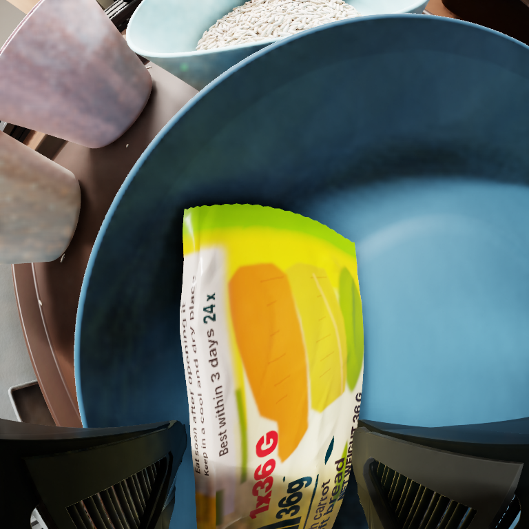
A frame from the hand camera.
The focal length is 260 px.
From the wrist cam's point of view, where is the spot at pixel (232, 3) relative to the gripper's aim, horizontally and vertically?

Left: 0.018m; up: 0.203m.

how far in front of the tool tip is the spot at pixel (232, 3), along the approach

0.009m.

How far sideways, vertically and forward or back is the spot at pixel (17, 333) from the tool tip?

Left: 0.188m; up: 0.008m; forward: 0.063m.

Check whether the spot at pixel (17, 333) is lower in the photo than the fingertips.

No.

